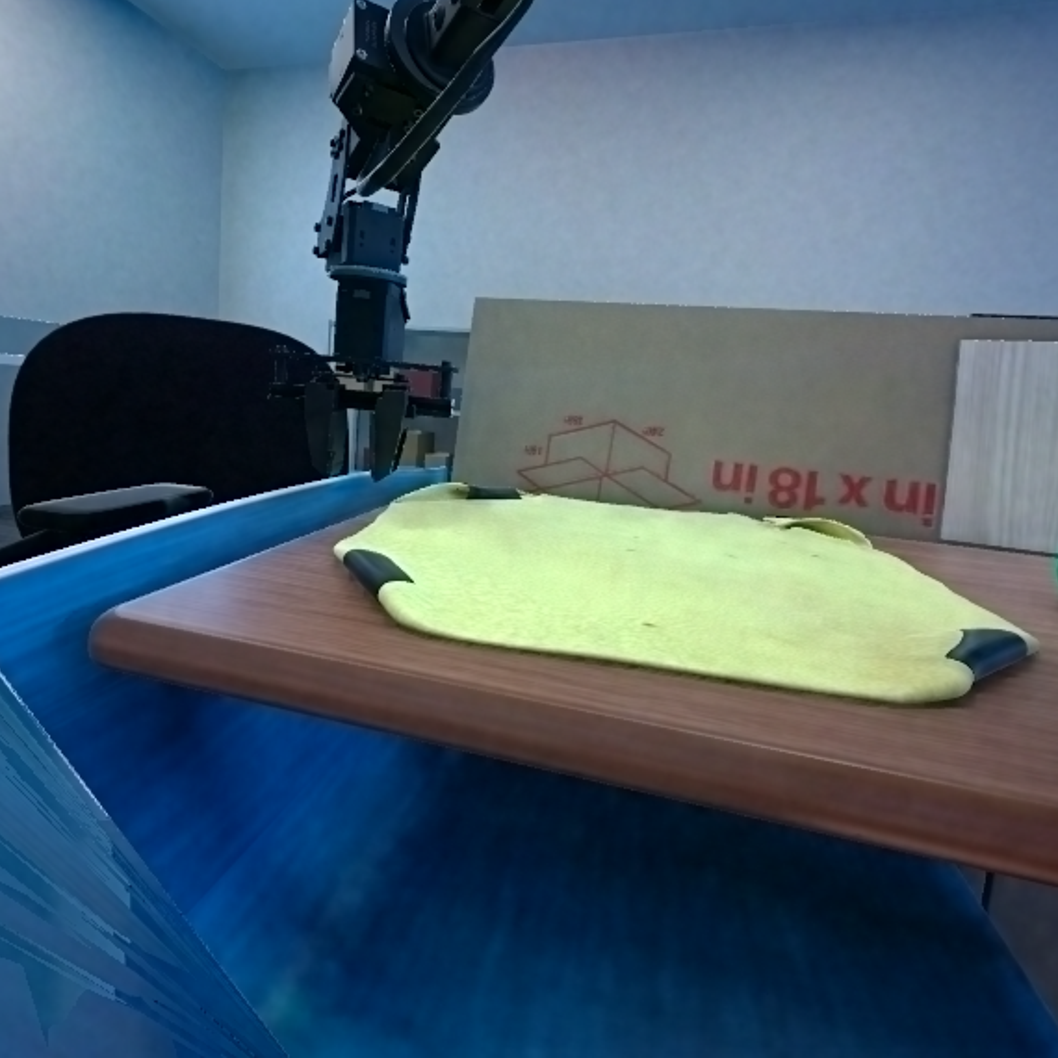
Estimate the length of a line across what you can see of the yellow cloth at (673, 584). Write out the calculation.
Actual span ≈ 28.1 cm
Opposite edges: (345, 538), (1033, 636)
Span in the image = √((1033 - 345)² + (636 - 538)²) = 695 px
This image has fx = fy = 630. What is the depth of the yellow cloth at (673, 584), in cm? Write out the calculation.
Depth = focal length · actual span / span in the image = 630 · 28.1 / 695 = 25.5 cm
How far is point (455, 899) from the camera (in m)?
0.353
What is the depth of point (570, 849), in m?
0.399
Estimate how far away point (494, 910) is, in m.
0.347
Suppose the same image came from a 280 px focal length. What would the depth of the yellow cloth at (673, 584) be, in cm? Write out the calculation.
Depth = focal length · actual span / span in the image = 280 · 28.1 / 695 = 11.3 cm
